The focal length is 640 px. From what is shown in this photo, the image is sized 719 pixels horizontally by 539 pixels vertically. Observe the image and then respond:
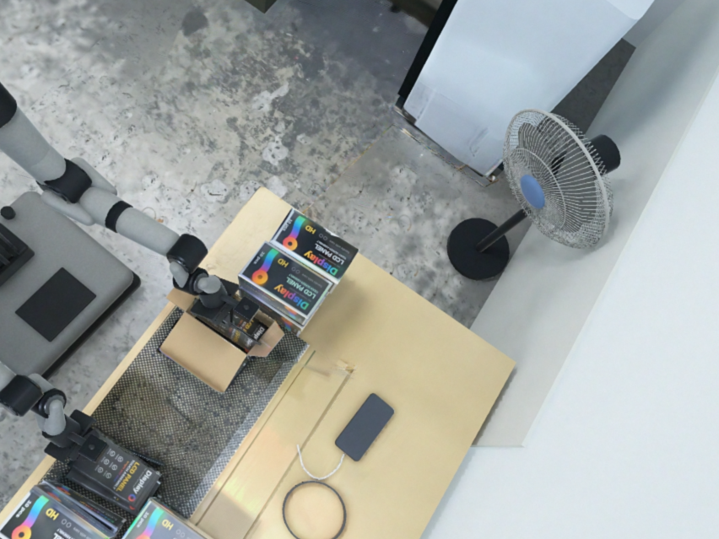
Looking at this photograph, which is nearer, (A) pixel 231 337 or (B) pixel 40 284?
(A) pixel 231 337

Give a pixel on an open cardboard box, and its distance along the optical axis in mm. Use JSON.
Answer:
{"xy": [207, 363], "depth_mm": 1478}

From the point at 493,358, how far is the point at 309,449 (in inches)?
20.99

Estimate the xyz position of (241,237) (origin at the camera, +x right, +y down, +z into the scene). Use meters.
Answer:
(-0.302, -0.082, 1.655)

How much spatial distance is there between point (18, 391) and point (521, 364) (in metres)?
1.185

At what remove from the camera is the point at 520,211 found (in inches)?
86.82

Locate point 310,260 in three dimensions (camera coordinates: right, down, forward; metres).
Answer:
(-0.112, -0.021, 1.462)

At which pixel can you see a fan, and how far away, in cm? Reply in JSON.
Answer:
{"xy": [484, 245], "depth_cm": 253.4}

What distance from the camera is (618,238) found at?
1648mm

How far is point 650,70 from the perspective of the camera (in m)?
2.514

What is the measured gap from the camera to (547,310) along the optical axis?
1.809 m

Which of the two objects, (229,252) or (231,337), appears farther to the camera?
(229,252)

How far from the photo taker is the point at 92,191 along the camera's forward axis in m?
1.289

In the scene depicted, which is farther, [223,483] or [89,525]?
[223,483]

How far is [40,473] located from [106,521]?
0.215 m

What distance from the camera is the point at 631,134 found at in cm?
216.7

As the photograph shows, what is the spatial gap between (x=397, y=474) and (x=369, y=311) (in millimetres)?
406

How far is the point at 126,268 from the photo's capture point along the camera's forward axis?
2.173 m

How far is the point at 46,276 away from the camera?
210.5 cm
